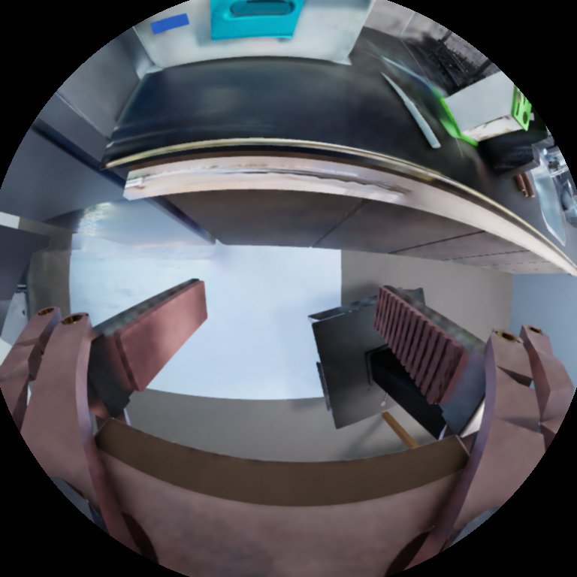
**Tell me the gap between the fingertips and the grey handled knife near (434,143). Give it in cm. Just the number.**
34.5

